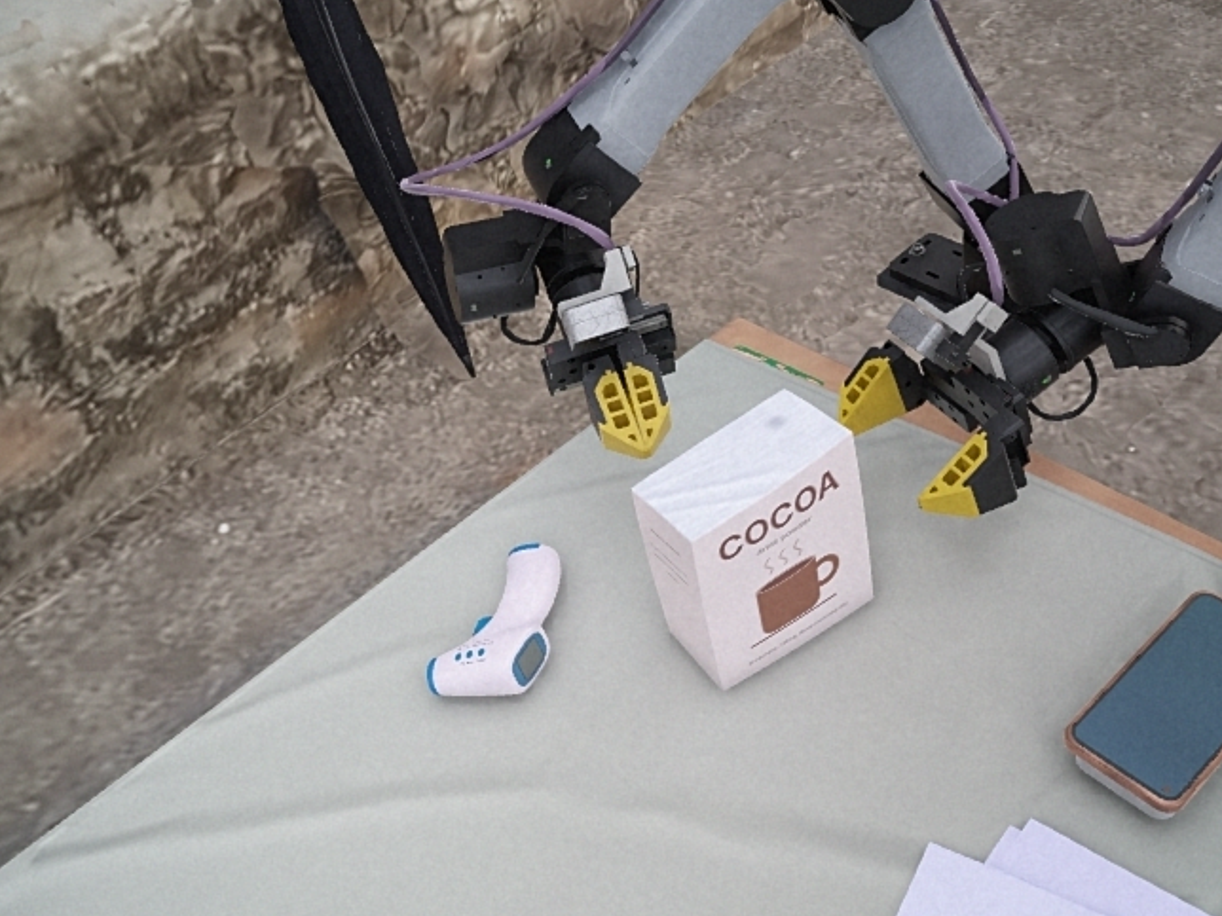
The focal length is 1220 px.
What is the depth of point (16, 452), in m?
1.552
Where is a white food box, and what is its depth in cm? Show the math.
Location: (765, 530)
Edge pixels: (660, 601), (859, 473)
Size in the image = sqrt((859 - 660)**2 + (601 - 473)**2) = 237 px
True size ~ 16.9 cm
Distance = focal length * true size / size in the image = 1220 * 16.9 / 237 = 87.0 cm
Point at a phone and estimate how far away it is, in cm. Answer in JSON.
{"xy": [1188, 714], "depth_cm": 76.8}
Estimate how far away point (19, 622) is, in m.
1.606
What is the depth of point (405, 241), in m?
1.681
